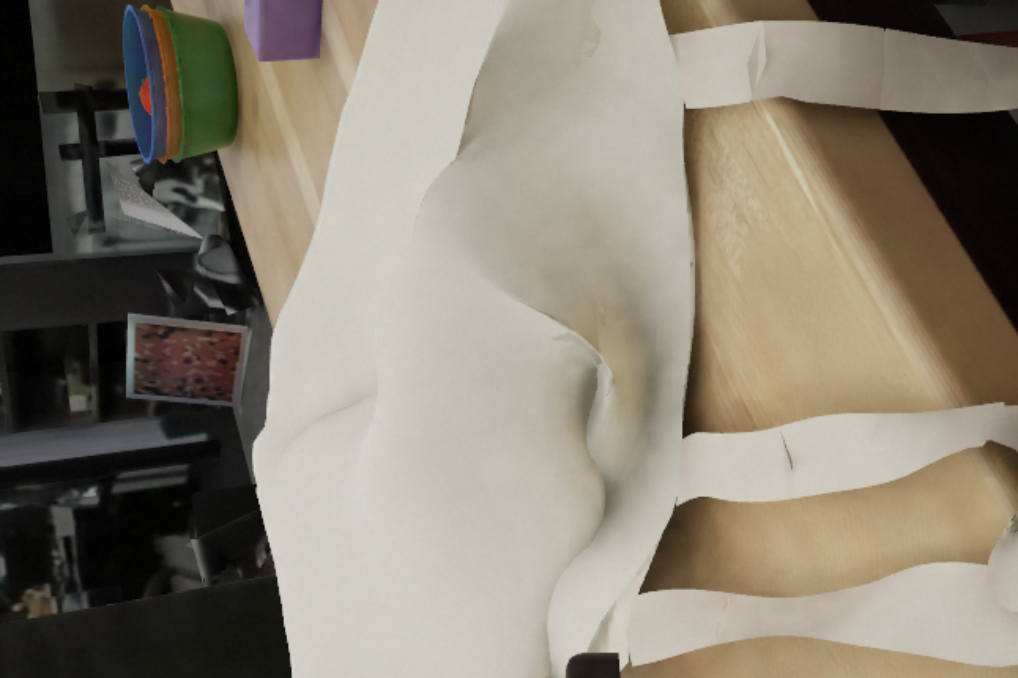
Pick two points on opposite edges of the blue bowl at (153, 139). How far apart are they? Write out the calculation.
True span ≈ 11.1 cm
Edge pixels: (136, 9), (154, 159)
Span in pixels = √((154 − 136)² + (159 − 9)²) = 151 px
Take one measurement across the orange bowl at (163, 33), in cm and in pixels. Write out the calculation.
True span ≈ 11.1 cm
Edge pixels: (156, 9), (172, 157)
Span in pixels = √((172 − 156)² + (157 − 9)²) = 149 px
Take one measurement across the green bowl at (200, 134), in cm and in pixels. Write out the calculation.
True span ≈ 10.3 cm
Edge pixels: (193, 16), (207, 151)
Span in pixels = √((207 − 193)² + (151 − 16)²) = 136 px
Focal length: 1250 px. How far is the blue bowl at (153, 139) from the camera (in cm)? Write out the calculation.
Depth = focal length × true span / span in pixels = 1250 × 11.1 / 151 = 91.9 cm
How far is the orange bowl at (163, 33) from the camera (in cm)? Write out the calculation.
Depth = focal length × true span / span in pixels = 1250 × 11.1 / 149 = 93.1 cm
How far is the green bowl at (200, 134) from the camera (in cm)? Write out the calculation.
Depth = focal length × true span / span in pixels = 1250 × 10.3 / 136 = 94.7 cm
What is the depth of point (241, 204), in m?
1.042
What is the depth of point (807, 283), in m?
0.377
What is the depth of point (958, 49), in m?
0.393
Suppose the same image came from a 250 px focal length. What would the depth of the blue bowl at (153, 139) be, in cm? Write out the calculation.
Depth = focal length × true span / span in pixels = 250 × 11.1 / 151 = 18.4 cm
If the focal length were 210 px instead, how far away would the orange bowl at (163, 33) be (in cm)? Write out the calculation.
Depth = focal length × true span / span in pixels = 210 × 11.1 / 149 = 15.6 cm
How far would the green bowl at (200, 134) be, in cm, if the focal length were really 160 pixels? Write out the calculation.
Depth = focal length × true span / span in pixels = 160 × 10.3 / 136 = 12.1 cm
